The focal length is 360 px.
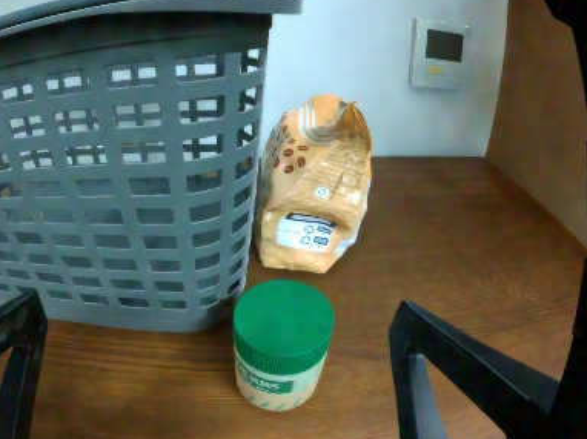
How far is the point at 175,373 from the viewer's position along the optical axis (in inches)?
10.63

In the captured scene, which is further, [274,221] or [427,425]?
[274,221]

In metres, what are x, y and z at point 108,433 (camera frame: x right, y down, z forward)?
(-0.133, 0.168, 0.213)

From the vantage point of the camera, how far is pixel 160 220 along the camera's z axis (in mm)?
407

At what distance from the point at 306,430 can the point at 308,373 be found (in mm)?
60

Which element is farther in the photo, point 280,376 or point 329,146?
point 329,146

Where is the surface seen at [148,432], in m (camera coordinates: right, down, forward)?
(-0.102, 0.164, 0.222)

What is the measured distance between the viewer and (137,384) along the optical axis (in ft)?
0.84

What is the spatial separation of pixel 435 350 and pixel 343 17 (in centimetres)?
55.6

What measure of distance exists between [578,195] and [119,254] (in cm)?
64.7

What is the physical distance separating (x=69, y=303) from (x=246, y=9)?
27.2cm

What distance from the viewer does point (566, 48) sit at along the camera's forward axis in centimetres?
42.9

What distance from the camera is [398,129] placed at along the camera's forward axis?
0.64 metres

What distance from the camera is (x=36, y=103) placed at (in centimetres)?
15.2

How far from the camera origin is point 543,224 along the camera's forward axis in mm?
499

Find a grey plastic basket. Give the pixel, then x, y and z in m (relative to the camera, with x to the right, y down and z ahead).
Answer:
(60, 241), at (-0.271, 0.028, 0.355)

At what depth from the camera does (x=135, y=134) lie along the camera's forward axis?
0.17 meters
